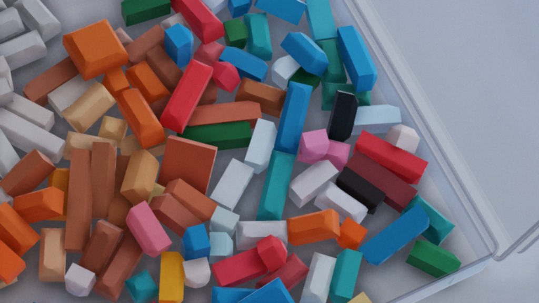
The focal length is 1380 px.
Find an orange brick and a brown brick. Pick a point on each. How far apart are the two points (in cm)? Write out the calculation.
Orange brick: at (90, 54), depth ≈ 39.6 cm
Brown brick: at (30, 169), depth ≈ 38.3 cm
Difference in the image plane ≈ 3.6 cm
Depth difference = 39.6 − 38.3 = 1.3 cm
Straight-line distance = √(difference in the image plane² + depth difference²) = √(3.6² + 1.3²) = 3.8 cm
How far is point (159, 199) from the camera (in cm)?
38.2
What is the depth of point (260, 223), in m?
0.387
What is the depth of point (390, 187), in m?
0.396
